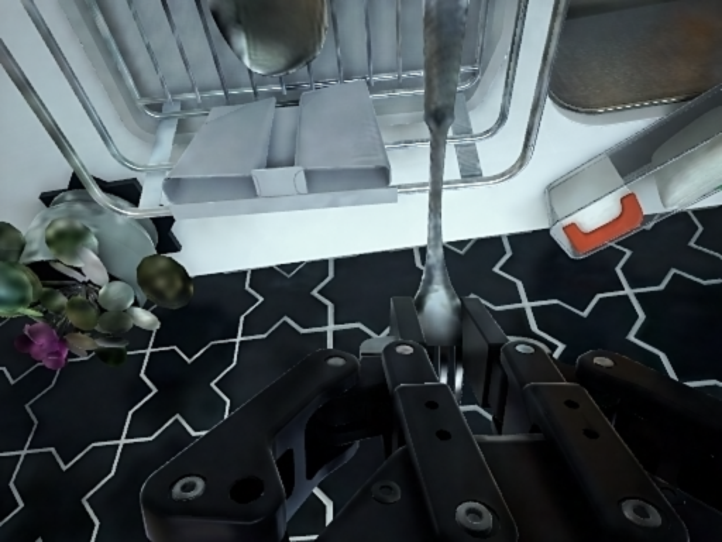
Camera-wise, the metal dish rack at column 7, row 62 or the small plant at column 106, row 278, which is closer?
the metal dish rack
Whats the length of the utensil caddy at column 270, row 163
approximately 149 millimetres
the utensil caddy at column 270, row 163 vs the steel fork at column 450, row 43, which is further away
the utensil caddy
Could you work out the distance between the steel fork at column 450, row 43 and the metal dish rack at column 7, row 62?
approximately 251 millimetres
